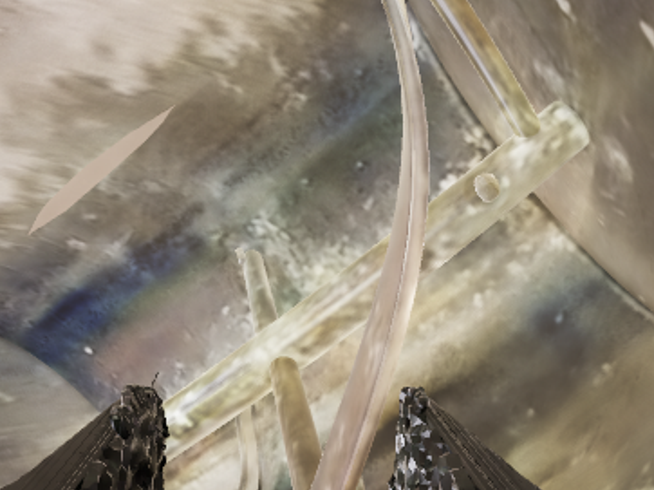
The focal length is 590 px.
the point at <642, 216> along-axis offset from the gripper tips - 21.3 cm.
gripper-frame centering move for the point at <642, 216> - Right: 21.7 cm / down: 6.1 cm.
